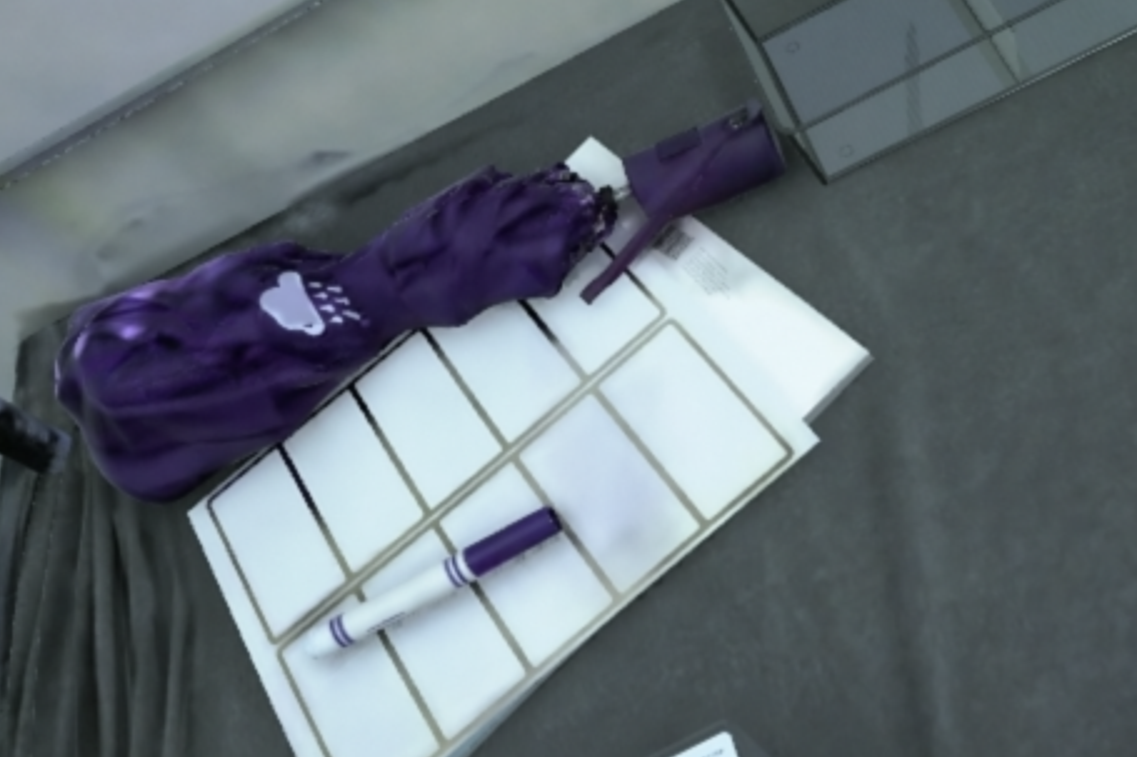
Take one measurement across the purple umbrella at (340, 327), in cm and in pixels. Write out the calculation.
True size ≈ 38.0 cm
Edge pixels: (77, 422), (786, 168)
Size in the image = √((786 - 77)² + (422 - 168)²) = 753 px
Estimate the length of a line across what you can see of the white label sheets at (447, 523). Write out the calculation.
True size ≈ 28.0 cm
Edge pixels: (262, 680), (703, 310)
Size in the image = √((703 - 262)² + (680 - 310)²) = 576 px
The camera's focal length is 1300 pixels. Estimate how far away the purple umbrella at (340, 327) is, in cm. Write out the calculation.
Depth = focal length · true size / size in the image = 1300 · 38.0 / 753 = 65.6 cm
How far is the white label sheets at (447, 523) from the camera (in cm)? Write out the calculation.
Depth = focal length · true size / size in the image = 1300 · 28.0 / 576 = 63.2 cm
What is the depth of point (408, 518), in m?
0.643
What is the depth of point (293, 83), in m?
0.726
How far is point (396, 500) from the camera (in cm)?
65.2
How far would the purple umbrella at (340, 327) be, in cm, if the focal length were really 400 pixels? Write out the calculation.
Depth = focal length · true size / size in the image = 400 · 38.0 / 753 = 20.2 cm
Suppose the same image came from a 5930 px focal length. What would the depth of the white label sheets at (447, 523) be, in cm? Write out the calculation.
Depth = focal length · true size / size in the image = 5930 · 28.0 / 576 = 288.3 cm
